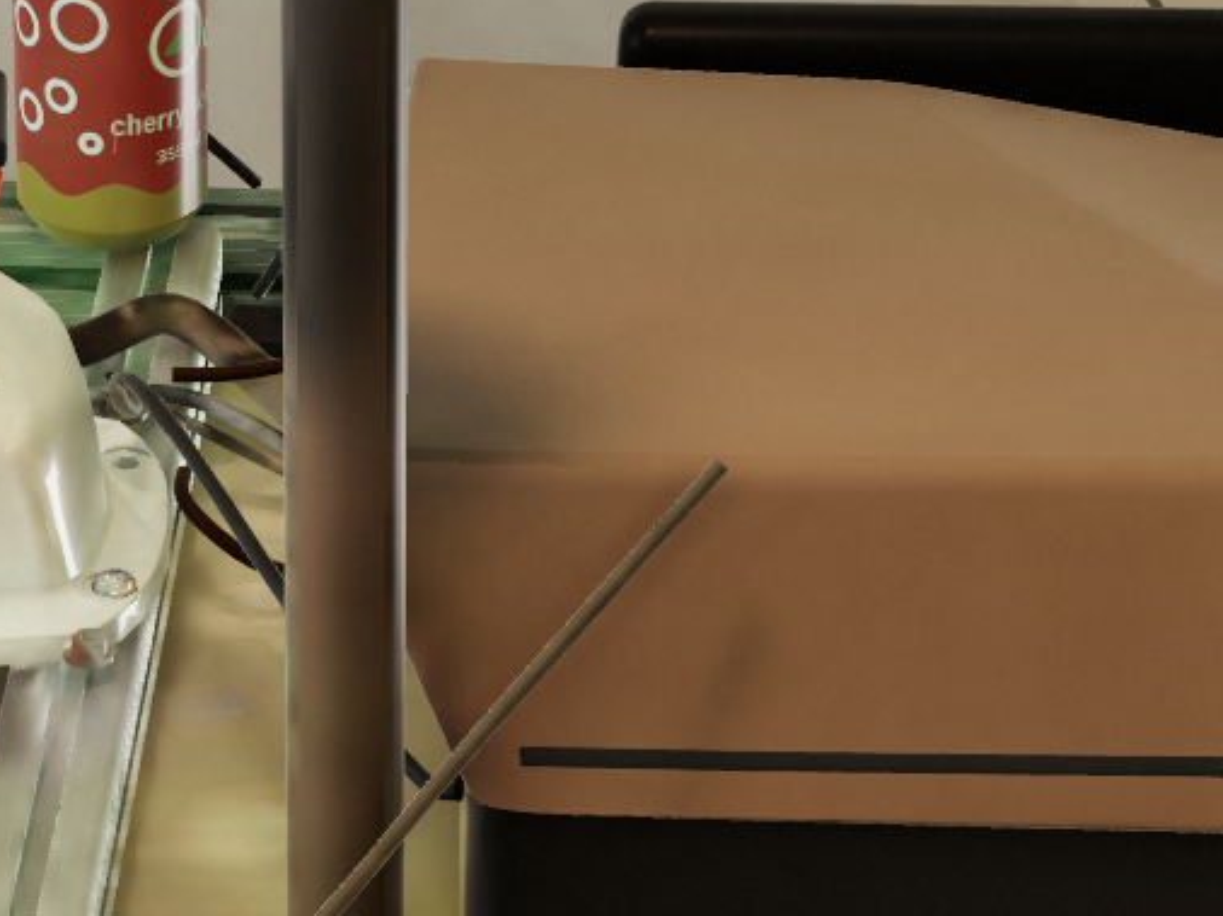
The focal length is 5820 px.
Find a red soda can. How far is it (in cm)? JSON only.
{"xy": [85, 134], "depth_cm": 191.6}
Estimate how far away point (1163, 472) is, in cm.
147.3
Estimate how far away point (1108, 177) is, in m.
1.680
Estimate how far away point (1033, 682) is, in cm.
147.6
